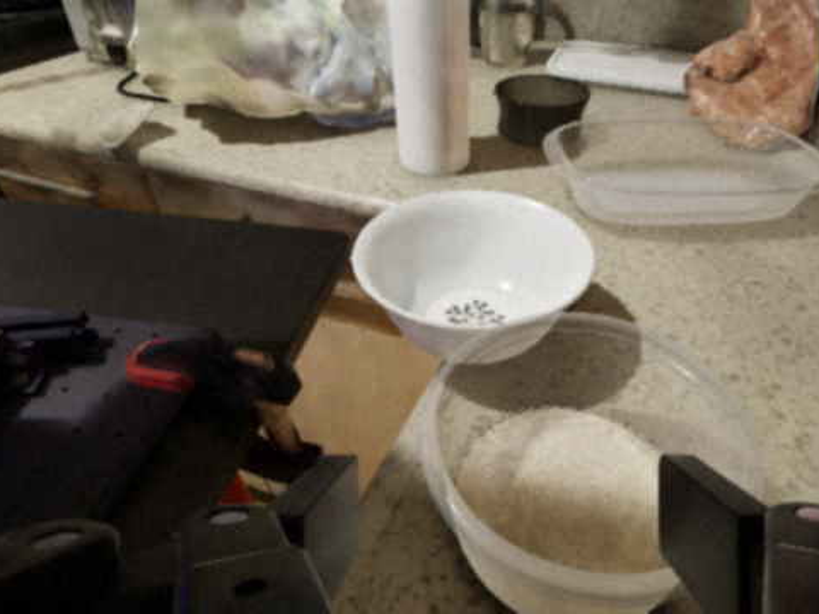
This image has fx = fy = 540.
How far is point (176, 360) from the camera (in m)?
0.313
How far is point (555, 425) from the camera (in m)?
0.297
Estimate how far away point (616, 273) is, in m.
0.429
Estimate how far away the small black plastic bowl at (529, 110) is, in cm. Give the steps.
Actual size ≈ 9.1 cm
Edge pixels: (500, 111), (583, 111)
Size in the image = 583 − 500 = 83 px
Distance = focal length × actual size ÷ size in the image = 540 × 9.1 ÷ 83 = 59.2 cm
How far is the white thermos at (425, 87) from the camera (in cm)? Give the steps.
Actual size ≈ 7.0 cm
Edge pixels: (394, 87), (469, 87)
Size in the image = 469 − 394 = 75 px
Distance = focal length × actual size ÷ size in the image = 540 × 7.0 ÷ 75 = 50.4 cm
